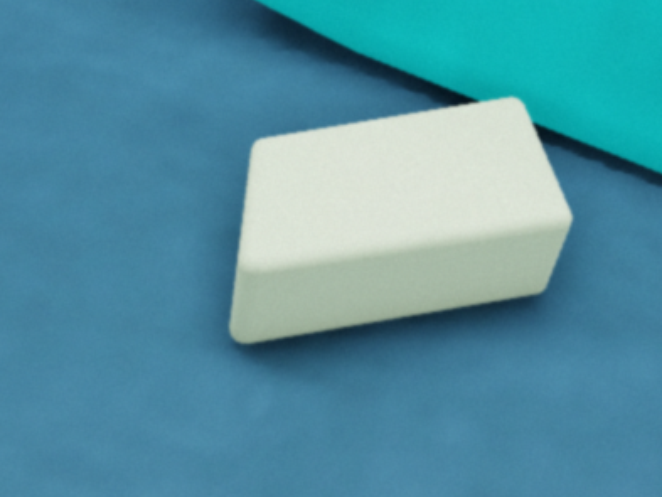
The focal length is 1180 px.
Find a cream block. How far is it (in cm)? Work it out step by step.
Pixel: (332, 214)
Endpoints: (374, 119), (408, 316)
Size in pixels = √((408 − 374)² + (316 − 119)²) = 200 px
Actual size ≈ 2.7 cm
Distance = focal length × actual size ÷ size in pixels = 1180 × 2.7 ÷ 200 = 15.9 cm
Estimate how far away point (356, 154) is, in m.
0.157
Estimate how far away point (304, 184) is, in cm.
15.1
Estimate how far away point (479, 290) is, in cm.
16.0
